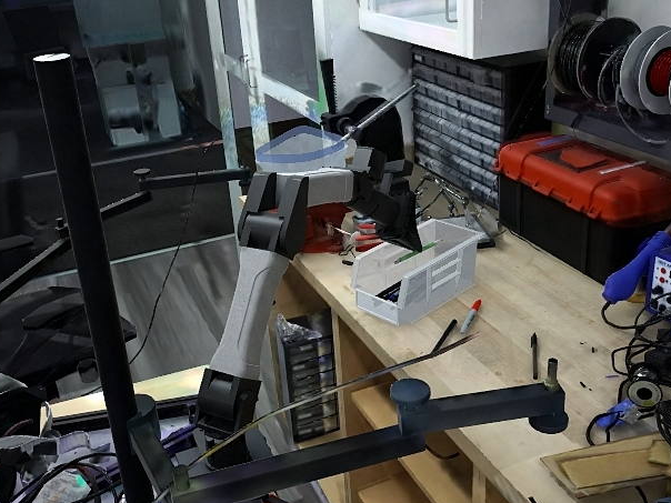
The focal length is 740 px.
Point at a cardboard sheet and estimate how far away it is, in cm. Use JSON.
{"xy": [602, 475], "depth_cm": 103.7}
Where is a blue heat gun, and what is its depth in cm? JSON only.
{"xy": [632, 273], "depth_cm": 147.3}
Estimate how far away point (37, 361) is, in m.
2.249
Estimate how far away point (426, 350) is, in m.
1.423
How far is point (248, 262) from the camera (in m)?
1.144
